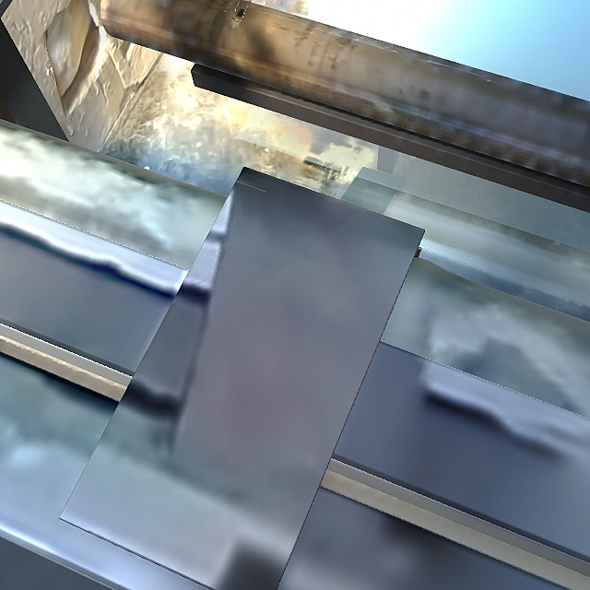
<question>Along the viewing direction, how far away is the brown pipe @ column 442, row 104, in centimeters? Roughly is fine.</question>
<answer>77 cm.</answer>
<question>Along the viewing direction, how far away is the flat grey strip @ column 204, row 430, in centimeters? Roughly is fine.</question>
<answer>37 cm.</answer>
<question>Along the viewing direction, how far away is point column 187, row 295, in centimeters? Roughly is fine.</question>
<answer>40 cm.</answer>
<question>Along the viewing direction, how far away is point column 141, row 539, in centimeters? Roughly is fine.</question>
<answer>35 cm.</answer>
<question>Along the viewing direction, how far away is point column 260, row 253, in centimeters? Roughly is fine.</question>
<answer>40 cm.</answer>
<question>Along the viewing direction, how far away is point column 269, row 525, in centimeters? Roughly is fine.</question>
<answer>35 cm.</answer>
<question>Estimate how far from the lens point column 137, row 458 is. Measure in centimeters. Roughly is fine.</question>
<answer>37 cm.</answer>
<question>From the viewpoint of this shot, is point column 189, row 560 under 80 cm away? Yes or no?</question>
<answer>Yes.</answer>
